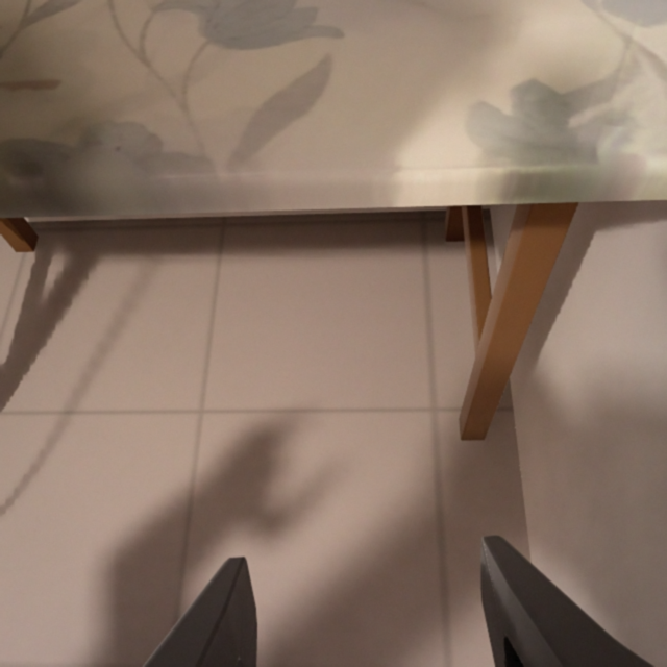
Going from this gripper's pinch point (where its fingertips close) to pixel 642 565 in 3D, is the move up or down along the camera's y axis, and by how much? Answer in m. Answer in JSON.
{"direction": "down", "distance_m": 0.159}

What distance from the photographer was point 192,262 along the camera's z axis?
1.303m

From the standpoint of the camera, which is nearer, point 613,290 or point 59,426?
point 613,290

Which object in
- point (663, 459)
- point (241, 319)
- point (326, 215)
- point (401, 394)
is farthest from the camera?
point (326, 215)

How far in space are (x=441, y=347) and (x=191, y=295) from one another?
0.480 meters

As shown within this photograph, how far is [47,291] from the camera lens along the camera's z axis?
1294 millimetres

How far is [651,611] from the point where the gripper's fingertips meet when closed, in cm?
54.9

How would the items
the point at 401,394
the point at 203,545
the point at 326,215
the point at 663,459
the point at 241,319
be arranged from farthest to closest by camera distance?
the point at 326,215 > the point at 241,319 > the point at 401,394 > the point at 203,545 > the point at 663,459

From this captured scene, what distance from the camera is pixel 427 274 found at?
125.3 centimetres

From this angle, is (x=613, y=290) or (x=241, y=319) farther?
(x=241, y=319)

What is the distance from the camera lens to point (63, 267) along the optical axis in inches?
51.92

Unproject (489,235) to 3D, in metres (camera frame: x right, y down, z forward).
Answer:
(0.301, -0.190, 1.286)

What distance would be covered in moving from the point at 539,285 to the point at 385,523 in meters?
0.521

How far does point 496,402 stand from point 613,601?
34.7 centimetres

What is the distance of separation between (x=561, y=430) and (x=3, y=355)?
0.984m

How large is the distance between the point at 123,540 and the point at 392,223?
752mm

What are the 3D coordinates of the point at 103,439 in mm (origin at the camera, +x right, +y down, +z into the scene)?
(-394, 181, 1140)

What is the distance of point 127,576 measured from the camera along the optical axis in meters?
1.030

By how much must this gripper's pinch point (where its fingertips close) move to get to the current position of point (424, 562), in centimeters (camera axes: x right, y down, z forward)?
(13.3, 30.7, 90.1)

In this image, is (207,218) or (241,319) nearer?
(241,319)

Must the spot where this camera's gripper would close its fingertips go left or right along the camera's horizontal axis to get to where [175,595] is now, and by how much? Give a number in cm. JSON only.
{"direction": "left", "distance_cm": 24.5}

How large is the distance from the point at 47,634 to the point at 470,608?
0.632m

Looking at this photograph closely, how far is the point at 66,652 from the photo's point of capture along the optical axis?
984 millimetres

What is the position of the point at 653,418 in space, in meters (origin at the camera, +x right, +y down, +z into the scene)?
(0.261, 0.069, 0.543)

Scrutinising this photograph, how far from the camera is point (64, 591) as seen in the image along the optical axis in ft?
3.366

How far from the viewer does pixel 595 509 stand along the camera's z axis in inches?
27.36

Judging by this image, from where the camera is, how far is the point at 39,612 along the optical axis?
1.014 m
